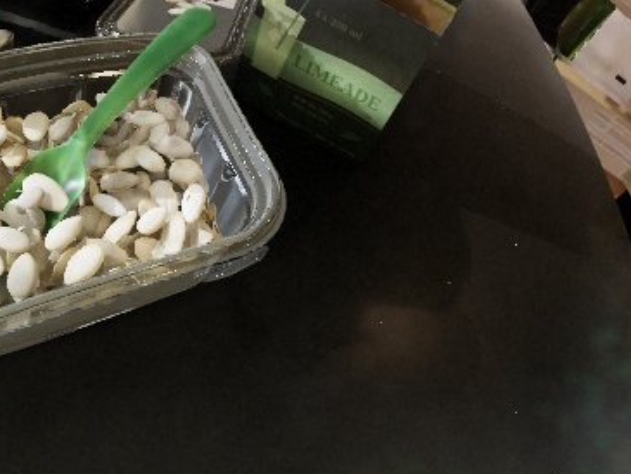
If I'm looking through this camera, how far away is the dark green box @ column 332, row 87?
[A] 5.9 inches
[B] 10.2 inches
-> B
Measure the straight-line distance from pixel column 128, row 160 to the dark green box @ column 332, row 87.
[A] 9.8 inches
[B] 5.4 inches
-> B
How far into the scene is pixel column 296, row 128, counting from the camera?
[A] 11.5 inches
[B] 24.7 inches
-> A
